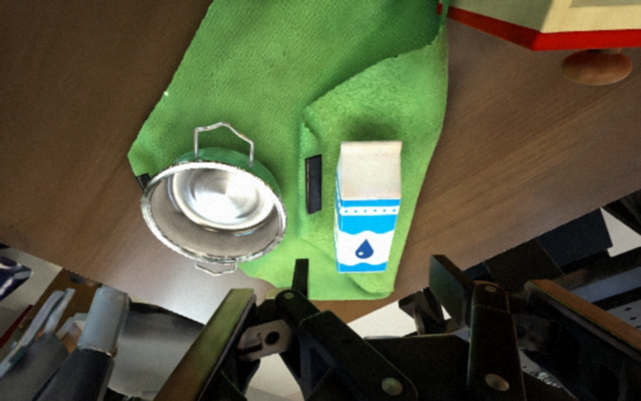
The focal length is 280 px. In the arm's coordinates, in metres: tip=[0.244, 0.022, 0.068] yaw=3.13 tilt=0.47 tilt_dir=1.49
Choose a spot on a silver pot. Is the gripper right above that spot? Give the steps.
Silver pot: pixel (215, 199)
Going straight down, the gripper lands at: (361, 230)
Offset right in the image ≈ -0.113 m
Offset up in the image ≈ -0.004 m
Image right, in the arm's axes = (cos(yaw), sin(yaw)) = (cos(3.13), sin(3.13)) = (-1.000, 0.012)
Image up, in the arm's axes = (-sin(yaw), cos(yaw)) = (-0.012, -1.000)
Move = offset right · image right + offset up · image up = -0.113 · (-1.000, 0.012) + (-0.004) · (-0.012, -1.000) = (0.113, 0.003) m
New position = tip + move = (0.244, 0.022) + (0.113, 0.003) = (0.357, 0.025) m
Length of the move = √(0.113² + 0.003²) = 0.113 m
Lined up (within 0.02 m)? 0.113 ≥ 0.02, so no
